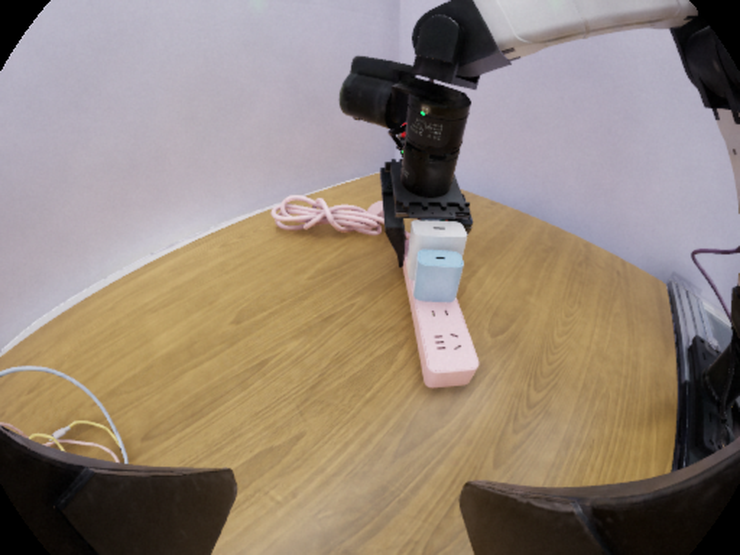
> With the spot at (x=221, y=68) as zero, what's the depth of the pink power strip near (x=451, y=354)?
-118 mm
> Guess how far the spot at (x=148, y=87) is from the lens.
277 mm
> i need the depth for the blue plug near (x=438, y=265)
254 mm
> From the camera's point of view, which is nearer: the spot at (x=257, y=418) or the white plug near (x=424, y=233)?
the spot at (x=257, y=418)
